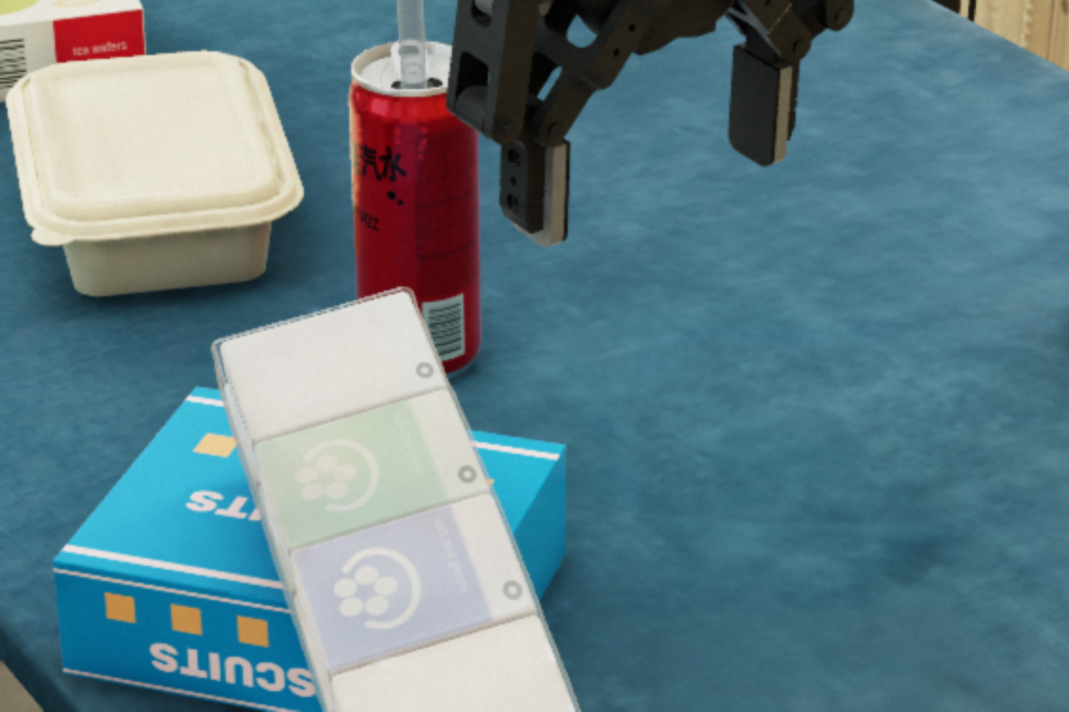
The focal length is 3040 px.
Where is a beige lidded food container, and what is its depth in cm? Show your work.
Position in the image: (249, 245)
Edge pixels: (70, 271), (267, 250)
Apparent span = √((267 - 70)² + (271 - 250)²) = 198 px
True span ≈ 9.4 cm
Distance = focal length · true span / apparent span = 3040 · 9.4 / 198 = 144.3 cm
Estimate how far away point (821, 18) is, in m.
0.996
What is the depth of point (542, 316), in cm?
143.5
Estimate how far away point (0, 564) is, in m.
1.246
